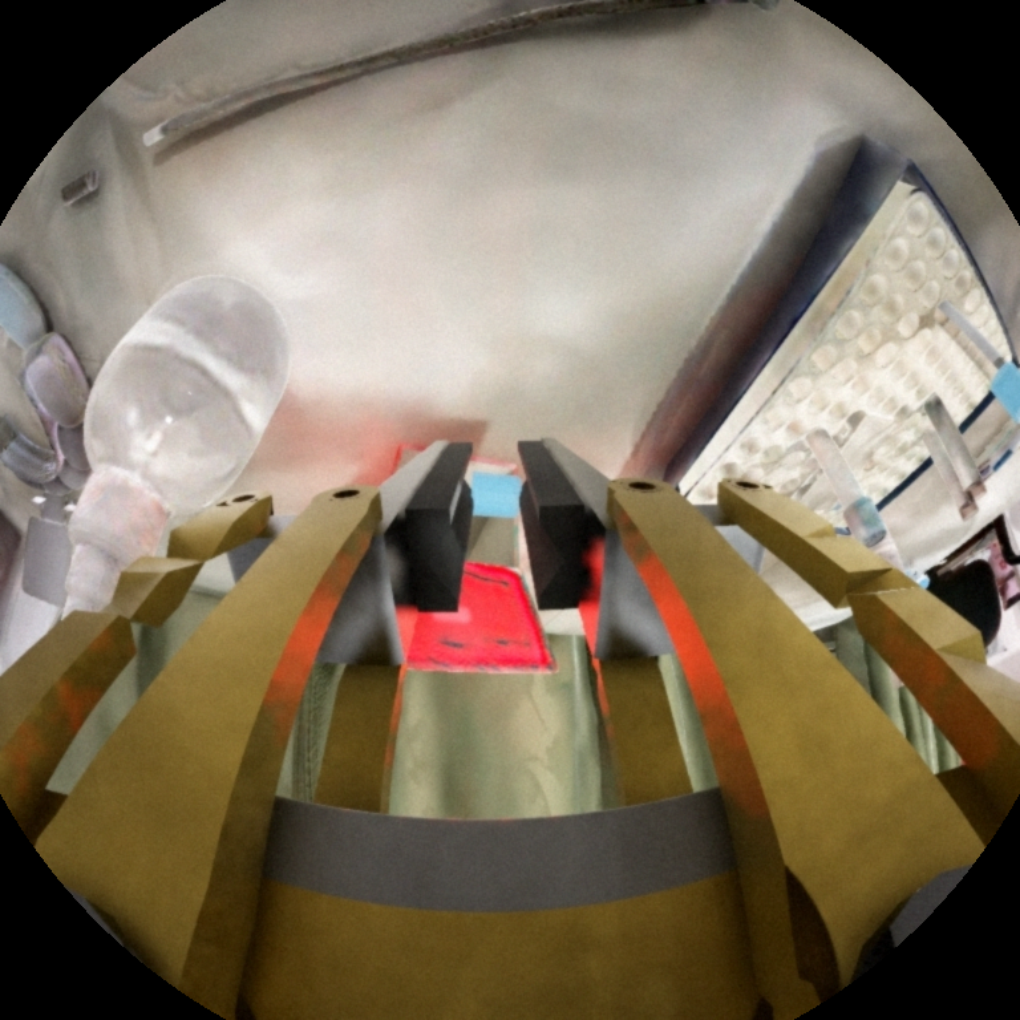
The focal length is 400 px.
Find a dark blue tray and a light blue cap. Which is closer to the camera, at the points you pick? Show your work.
Dark blue tray: pixel (802, 287), depth: about 9.0 cm
Light blue cap: pixel (489, 502), depth: about 12.8 cm
Compare the depths: 9.0 < 12.8
Closer: dark blue tray
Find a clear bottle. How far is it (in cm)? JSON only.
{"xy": [174, 421], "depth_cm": 7.3}
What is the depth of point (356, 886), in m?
0.011
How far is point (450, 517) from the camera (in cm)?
6.6
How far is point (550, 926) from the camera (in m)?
0.010
